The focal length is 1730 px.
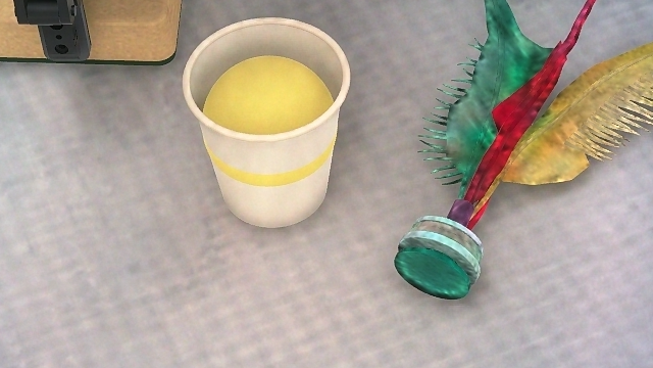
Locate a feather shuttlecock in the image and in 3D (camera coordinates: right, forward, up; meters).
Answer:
(522,153), at (0.090, 0.796, 0.014)

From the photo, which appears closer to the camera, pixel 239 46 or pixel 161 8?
pixel 239 46

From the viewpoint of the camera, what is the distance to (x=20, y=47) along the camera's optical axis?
0.852 m

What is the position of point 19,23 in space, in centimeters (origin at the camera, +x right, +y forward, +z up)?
(-13.8, 77.7, 7.2)

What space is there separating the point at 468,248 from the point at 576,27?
0.444 ft

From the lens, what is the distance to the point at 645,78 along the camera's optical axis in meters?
0.828

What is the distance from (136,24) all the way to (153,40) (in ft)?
0.042

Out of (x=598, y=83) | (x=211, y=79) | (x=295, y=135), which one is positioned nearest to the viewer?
(x=295, y=135)

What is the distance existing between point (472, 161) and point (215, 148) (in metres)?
0.119

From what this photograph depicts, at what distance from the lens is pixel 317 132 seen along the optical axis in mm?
738

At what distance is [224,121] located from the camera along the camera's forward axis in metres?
0.746

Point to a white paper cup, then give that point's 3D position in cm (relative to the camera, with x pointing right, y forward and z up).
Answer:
(218,45), at (-4.8, 76.6, 6.1)

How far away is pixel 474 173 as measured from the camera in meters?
0.774

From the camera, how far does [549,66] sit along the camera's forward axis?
799 mm

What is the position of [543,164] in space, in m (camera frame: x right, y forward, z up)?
(0.100, 0.796, 0.009)

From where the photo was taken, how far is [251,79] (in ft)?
2.452

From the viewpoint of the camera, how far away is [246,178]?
75.5 cm

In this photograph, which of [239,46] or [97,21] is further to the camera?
[97,21]

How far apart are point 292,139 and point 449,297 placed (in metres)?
0.100
